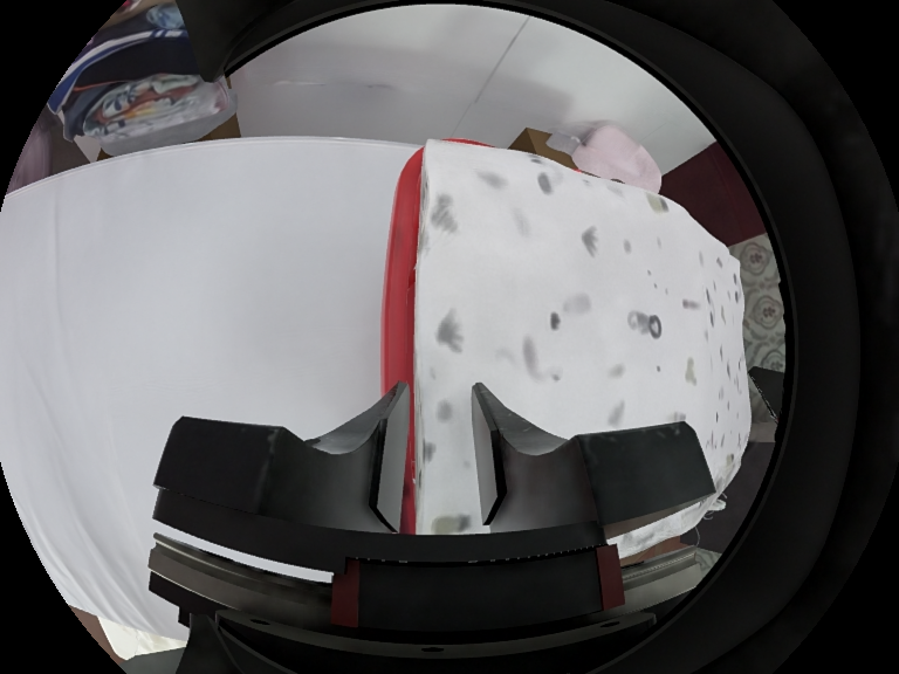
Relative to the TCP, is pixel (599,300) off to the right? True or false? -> True.
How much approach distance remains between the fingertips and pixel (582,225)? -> Approximately 3.9 inches.
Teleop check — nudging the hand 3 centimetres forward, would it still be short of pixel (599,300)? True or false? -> True.
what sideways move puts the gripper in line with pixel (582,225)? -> 3.7 inches to the right.
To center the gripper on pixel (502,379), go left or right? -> Right.
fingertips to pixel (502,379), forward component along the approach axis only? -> Approximately 0.6 inches.
